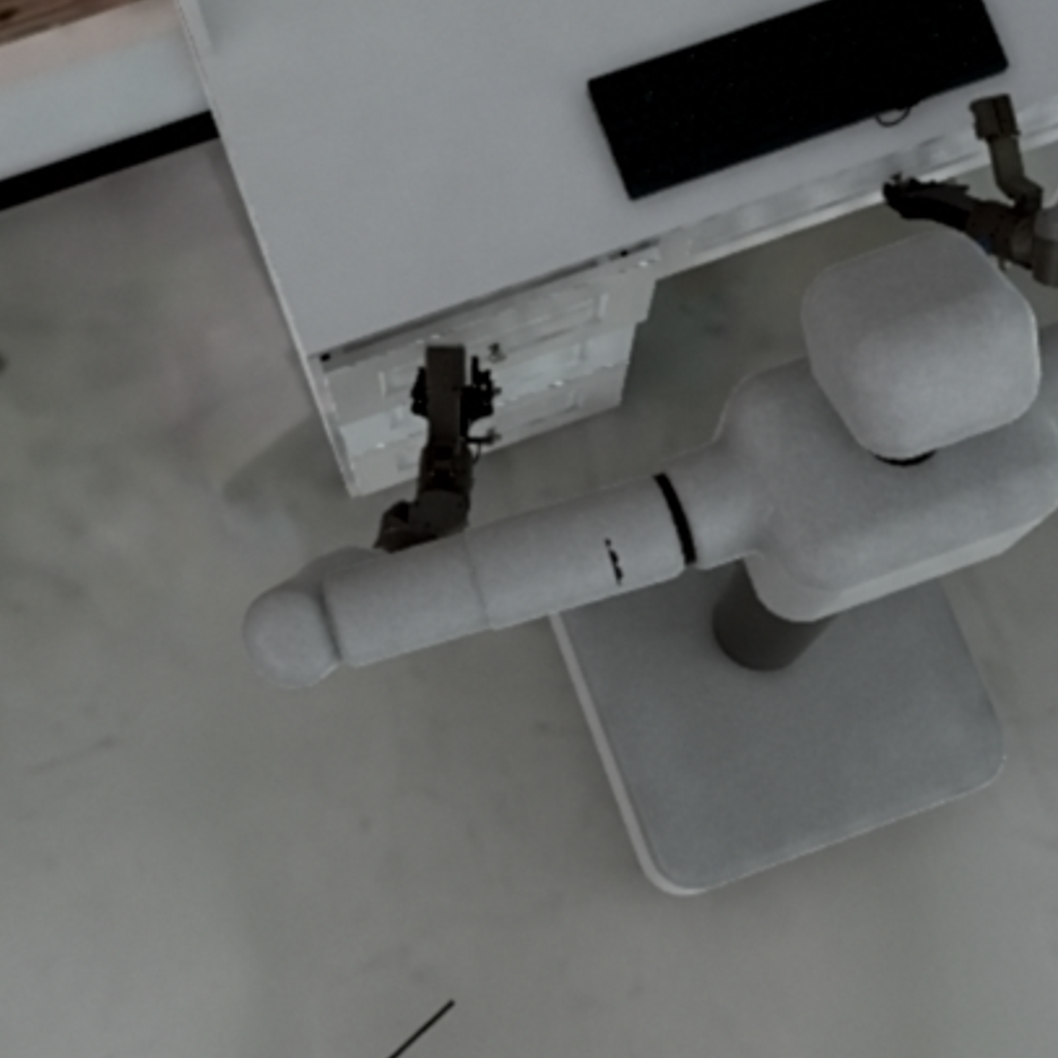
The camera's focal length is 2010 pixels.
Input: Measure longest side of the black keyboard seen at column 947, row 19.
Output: ~0.45 m.
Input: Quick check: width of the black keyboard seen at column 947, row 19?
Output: ~0.14 m.
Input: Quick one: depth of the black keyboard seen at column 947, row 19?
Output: ~2.19 m.
